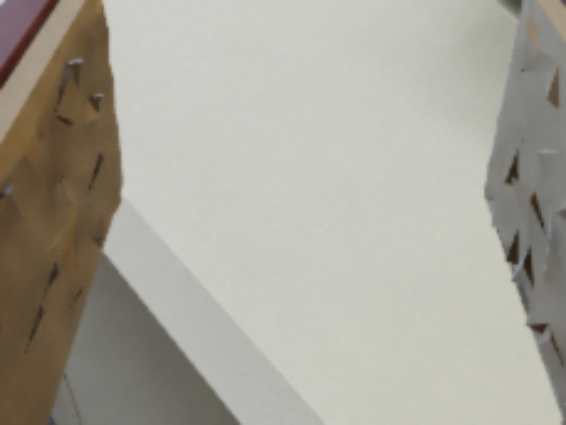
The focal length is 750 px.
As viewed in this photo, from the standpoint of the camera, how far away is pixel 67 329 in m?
0.058

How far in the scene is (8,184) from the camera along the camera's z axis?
4.4 centimetres

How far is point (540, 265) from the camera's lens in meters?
0.060

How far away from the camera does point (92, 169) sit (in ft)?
0.205

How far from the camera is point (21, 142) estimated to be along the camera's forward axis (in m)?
0.045

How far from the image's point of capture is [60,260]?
55mm

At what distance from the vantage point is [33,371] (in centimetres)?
5.0

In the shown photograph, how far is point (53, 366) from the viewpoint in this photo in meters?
0.053
